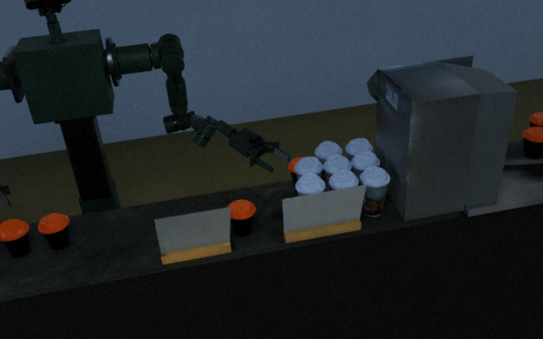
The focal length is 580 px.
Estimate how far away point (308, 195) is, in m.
1.712
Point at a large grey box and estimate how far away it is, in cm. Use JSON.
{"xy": [444, 108], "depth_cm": 162.3}
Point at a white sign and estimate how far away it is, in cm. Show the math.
Location: (181, 230)
Edges: (158, 241), (229, 230)
Size in pixels = √((229 - 158)² + (241 - 230)²) = 72 px
Real size ≈ 21.0 cm
Depth = focal length · real size / size in pixels = 580 · 21.0 / 72 = 169.2 cm
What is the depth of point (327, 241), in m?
1.779
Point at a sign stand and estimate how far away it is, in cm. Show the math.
Location: (331, 221)
Edges: (283, 221), (362, 207)
Size in pixels = √((362 - 283)² + (221 - 207)²) = 80 px
Real size ≈ 24.8 cm
Depth = focal length · real size / size in pixels = 580 · 24.8 / 80 = 179.8 cm
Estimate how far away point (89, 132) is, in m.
2.283
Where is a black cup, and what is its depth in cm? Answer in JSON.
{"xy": [59, 240], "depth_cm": 177.4}
